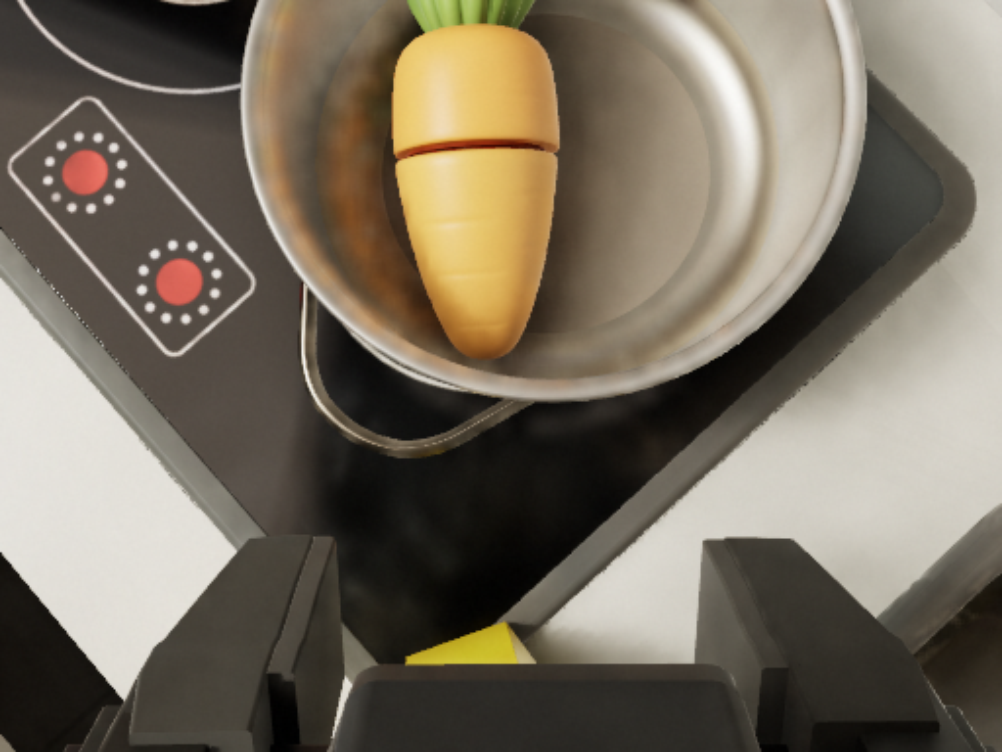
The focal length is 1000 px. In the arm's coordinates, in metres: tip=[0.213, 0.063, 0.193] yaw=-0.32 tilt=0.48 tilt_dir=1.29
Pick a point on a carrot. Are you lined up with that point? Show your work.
Carrot: at (488, 300)
Where the gripper would land: (520, 549)
Offset right in the image ≈ -0.007 m
Offset up in the image ≈ 0.055 m
Image right, in the arm's axes = (cos(yaw), sin(yaw)) = (cos(-0.32), sin(-0.32)) = (0.949, -0.315)
Image up, in the arm's axes = (-sin(yaw), cos(yaw)) = (0.315, 0.949)
Move = offset right × image right + offset up × image up = -0.007 × (0.949, -0.315) + 0.055 × (0.315, 0.949) = (0.011, 0.054) m
Target = tip + move = (0.213, 0.063) + (0.011, 0.054) = (0.224, 0.117) m
Distance to move = √(0.011² + 0.054²) = 0.055 m
Lined up (within 0.02 m)? 0.055 ≥ 0.02, so no
